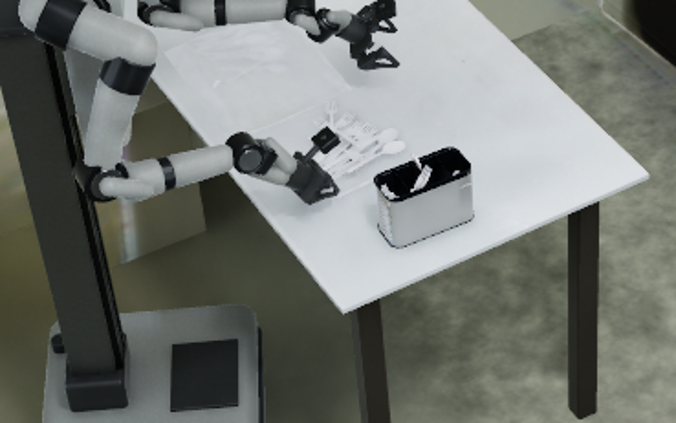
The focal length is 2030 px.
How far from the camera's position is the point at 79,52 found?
3.737 m

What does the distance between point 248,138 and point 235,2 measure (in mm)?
373

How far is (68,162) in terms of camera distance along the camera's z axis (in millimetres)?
3963

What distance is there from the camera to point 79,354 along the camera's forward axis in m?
4.327

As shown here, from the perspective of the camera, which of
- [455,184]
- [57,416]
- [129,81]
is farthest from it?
[57,416]

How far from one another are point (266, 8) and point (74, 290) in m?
0.709

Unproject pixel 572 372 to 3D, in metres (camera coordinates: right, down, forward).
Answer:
(0.518, 0.356, 4.478)

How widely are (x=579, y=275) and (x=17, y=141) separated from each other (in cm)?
120.2

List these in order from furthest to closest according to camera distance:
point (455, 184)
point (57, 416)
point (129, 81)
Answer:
point (57, 416), point (455, 184), point (129, 81)

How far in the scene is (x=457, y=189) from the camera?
3.892m

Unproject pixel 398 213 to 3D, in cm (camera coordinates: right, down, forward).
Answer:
(11.5, 0.3, 386.1)

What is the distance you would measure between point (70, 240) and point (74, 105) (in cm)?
36.3

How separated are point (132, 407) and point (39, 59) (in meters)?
0.950

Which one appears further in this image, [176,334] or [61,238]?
[176,334]

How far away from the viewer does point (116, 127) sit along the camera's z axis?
3642mm

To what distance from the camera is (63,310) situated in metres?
4.235

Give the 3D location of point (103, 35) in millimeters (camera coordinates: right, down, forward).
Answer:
(-412, -309, 3570)

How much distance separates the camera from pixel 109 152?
12.038 feet

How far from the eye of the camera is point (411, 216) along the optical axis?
3.881 m

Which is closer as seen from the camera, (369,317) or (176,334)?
(369,317)

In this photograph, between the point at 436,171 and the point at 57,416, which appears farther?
the point at 57,416

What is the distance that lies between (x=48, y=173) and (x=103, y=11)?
494mm

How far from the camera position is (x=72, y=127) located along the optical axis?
155.90 inches
